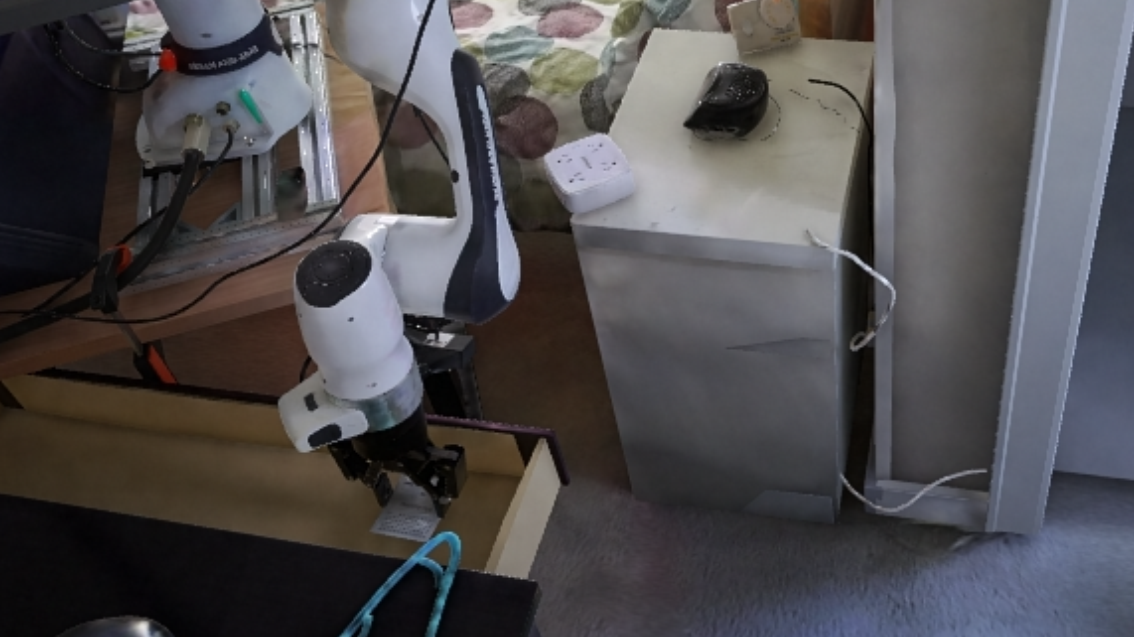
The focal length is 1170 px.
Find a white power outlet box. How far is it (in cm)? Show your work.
Position in the image: (604, 167)
Edges: (552, 188), (625, 159)
Span in the image = sqrt((625 - 552)**2 + (188 - 159)**2) = 79 px
True span ~ 10.7 cm
Depth = focal length * true span / span in the image = 1170 * 10.7 / 79 = 158.5 cm
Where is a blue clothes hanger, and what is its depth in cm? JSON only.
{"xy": [429, 636], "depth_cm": 103.4}
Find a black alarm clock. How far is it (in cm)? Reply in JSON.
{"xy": [737, 114], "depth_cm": 163.9}
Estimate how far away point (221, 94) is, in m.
1.441
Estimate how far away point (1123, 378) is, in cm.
212.9
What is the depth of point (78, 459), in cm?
138.6
